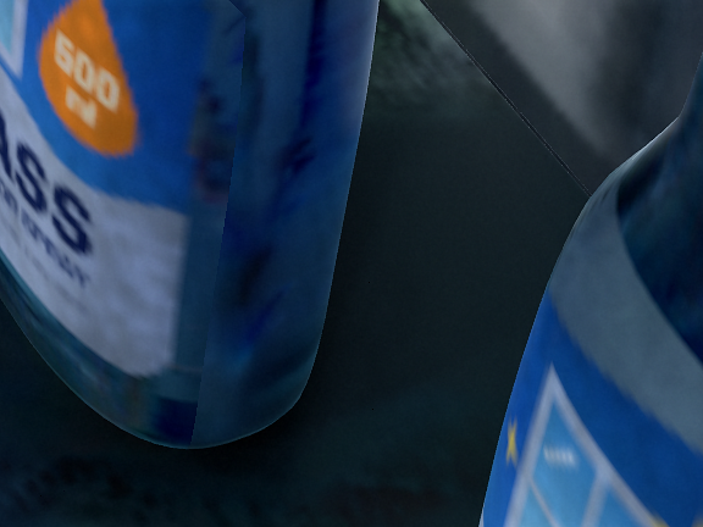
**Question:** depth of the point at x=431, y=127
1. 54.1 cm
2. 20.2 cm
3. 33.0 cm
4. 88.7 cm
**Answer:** 1

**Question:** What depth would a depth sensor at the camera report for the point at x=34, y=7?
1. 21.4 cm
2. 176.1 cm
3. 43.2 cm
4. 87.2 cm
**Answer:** 3

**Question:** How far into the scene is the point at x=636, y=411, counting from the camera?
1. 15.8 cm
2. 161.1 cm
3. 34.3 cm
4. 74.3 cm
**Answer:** 3

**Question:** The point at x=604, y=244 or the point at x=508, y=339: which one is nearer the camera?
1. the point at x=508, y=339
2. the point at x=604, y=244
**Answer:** 2

